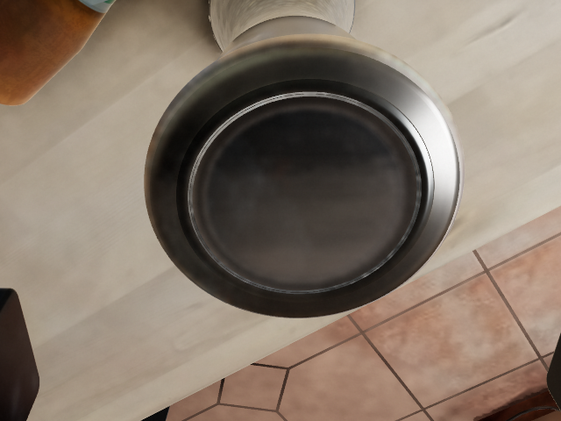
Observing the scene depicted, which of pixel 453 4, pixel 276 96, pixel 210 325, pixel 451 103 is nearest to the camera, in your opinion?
pixel 276 96

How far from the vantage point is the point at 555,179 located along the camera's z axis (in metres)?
0.33

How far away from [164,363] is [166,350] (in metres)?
0.01

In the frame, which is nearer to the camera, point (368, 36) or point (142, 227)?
point (368, 36)

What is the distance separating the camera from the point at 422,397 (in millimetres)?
1730

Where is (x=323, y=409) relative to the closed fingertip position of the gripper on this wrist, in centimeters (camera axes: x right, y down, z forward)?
(12.7, 57.9, 164.3)

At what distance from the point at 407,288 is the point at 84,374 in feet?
4.00

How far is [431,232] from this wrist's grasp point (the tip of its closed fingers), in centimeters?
3.5

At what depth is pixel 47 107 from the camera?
0.30 m

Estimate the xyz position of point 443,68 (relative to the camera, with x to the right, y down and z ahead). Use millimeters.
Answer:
(83, -72, 299)

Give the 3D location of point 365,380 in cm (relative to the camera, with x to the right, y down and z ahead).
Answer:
(24.3, 48.8, 169.1)

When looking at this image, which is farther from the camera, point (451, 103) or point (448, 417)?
point (448, 417)

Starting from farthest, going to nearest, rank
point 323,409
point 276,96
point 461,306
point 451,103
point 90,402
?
point 323,409
point 461,306
point 90,402
point 451,103
point 276,96

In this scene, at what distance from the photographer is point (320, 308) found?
0.13 metres

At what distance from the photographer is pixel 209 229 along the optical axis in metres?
0.12

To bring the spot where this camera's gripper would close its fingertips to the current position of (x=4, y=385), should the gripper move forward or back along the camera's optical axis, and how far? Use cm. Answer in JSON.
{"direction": "back", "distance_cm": 2.2}

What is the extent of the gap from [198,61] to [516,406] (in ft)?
5.74

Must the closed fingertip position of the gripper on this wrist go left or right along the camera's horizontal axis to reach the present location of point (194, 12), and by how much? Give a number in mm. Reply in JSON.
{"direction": "left", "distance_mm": 44}

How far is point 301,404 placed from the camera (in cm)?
173.7

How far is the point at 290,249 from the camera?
125 millimetres

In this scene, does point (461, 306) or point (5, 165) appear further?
point (461, 306)

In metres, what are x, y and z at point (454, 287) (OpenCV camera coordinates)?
(0.450, 0.198, 1.527)

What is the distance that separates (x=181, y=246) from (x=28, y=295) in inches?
11.18

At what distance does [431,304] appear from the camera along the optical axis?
1555 millimetres

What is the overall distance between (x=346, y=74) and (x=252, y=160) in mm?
24

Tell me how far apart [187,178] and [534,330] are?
1682mm

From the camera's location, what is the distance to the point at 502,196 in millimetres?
337
